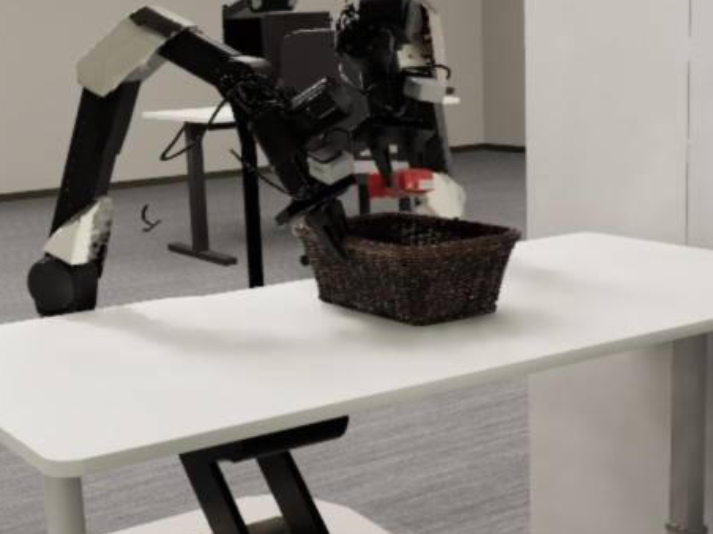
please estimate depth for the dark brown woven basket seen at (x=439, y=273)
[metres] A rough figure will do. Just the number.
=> 1.6
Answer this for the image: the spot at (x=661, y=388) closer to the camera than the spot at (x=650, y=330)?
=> No
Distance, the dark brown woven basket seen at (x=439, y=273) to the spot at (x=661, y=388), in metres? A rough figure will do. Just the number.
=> 0.8
